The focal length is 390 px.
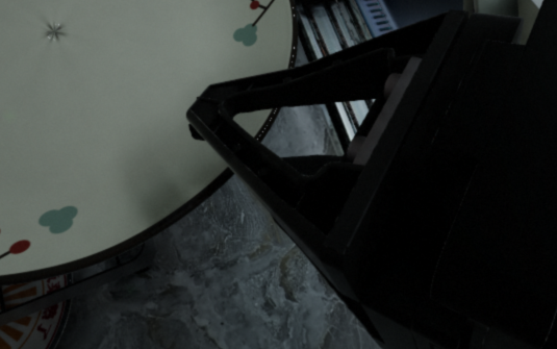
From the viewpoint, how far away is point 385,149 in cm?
7.0

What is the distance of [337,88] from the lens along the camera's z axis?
0.342 feet

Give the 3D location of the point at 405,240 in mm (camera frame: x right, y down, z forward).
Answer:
(25, 12, 76)

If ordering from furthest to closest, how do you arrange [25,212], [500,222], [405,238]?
1. [25,212]
2. [405,238]
3. [500,222]

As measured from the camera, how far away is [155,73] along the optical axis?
0.165m

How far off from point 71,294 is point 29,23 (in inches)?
9.55

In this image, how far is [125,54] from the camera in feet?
0.543

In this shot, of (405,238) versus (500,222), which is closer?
(500,222)

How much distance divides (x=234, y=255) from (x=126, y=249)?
27.6cm

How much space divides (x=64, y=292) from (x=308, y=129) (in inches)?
10.95

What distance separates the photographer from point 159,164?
0.153 metres

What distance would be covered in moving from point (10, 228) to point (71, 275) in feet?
0.838

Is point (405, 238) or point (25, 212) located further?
point (25, 212)

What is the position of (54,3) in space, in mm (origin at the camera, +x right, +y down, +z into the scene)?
(-95, -74, 169)

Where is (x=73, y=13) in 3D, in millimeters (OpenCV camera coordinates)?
(-87, -70, 169)

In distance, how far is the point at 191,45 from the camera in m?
0.171

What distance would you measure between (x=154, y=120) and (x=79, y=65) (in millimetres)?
39

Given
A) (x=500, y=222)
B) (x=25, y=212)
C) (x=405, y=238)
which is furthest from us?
(x=25, y=212)

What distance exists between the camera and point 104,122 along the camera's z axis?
15.7 centimetres

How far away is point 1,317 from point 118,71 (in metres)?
0.247

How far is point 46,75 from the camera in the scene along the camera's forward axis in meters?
0.159

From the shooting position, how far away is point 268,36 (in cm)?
16.6

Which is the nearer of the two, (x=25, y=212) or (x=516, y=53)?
(x=516, y=53)
